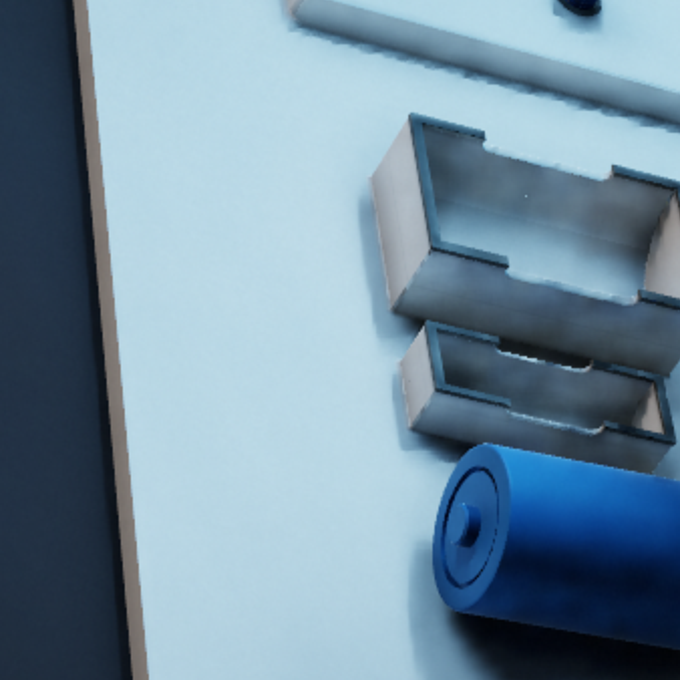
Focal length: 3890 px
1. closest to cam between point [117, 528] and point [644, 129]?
point [117, 528]
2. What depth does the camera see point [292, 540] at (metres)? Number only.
0.74
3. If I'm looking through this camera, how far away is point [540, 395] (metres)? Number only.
0.80
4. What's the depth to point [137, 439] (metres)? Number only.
0.74
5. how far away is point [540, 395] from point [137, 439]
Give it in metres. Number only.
0.10
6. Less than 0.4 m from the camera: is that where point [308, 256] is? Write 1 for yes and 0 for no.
0
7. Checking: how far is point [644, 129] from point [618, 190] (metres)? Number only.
0.05
